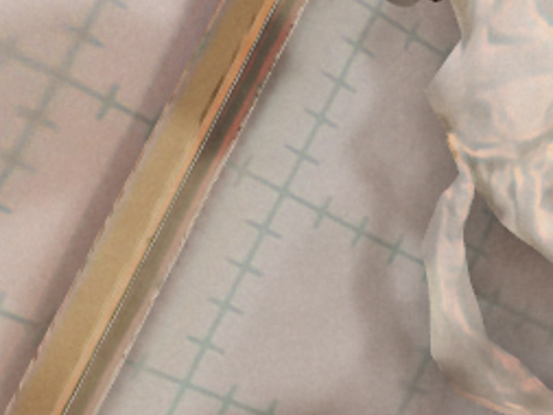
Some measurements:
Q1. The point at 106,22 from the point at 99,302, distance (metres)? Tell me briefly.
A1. 0.062 metres or so.

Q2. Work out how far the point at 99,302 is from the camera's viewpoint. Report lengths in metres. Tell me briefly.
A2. About 0.142 metres.

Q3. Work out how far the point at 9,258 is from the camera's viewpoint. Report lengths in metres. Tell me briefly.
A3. Looks like 0.161 metres.

